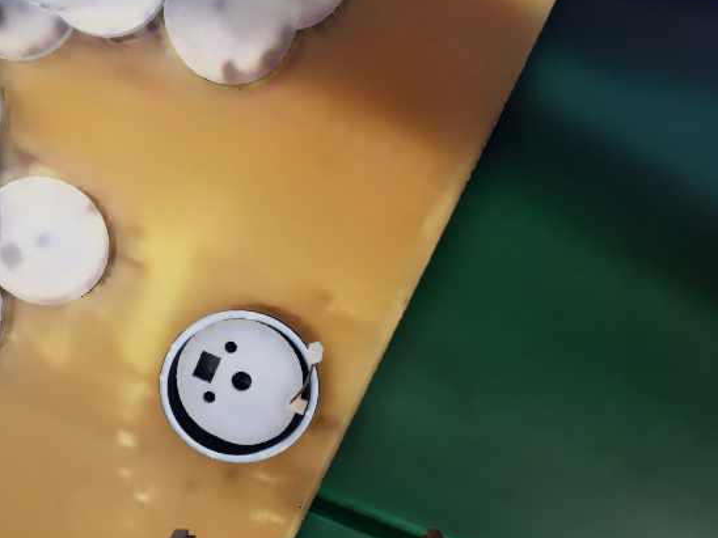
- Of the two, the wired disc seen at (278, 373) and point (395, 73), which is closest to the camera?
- the wired disc seen at (278, 373)
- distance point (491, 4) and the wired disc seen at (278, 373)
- 0.181 meters
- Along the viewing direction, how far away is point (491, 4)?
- 0.150 meters
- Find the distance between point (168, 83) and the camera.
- 0.120 meters
